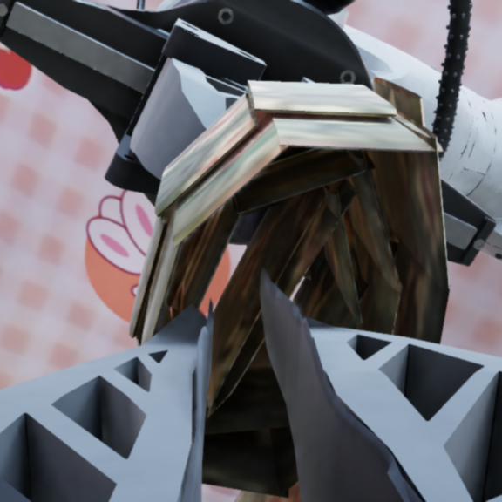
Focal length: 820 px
Along the approach axis only, how far from the fingertips to pixel (102, 23)? Answer in a sentence. Answer: In the gripper's forward direction, the gap from the tips to pixel (102, 23) measures 4.7 inches.
how far is pixel (102, 23) off the gripper line vertically in the hand cam
Answer in a sentence. Answer: To bring the jaws onto pixel (102, 23) vertically in the wrist view, the gripper should travel 1.2 inches up.
Still short of pixel (413, 68) after the jaws advance 20 inches straight ahead? Answer yes or no. Answer: No
Determine if pixel (413, 68) is positioned left of the end effector. Answer yes or no. Answer: No
What's the horizontal offset of pixel (102, 23) from the tool tip in this view? Answer in a sentence. Answer: The sideways correction needed to align the end effector with pixel (102, 23) is 1.1 inches to the left.
For the fingertips to meet pixel (165, 231), what sideways, vertical and forward/back shift is required? Answer in a sentence. Answer: Along the gripper's own axes, pixel (165, 231) is offset from the fingertips by 0.4 inches to the left, 0.3 inches up and 0.5 inches forward.
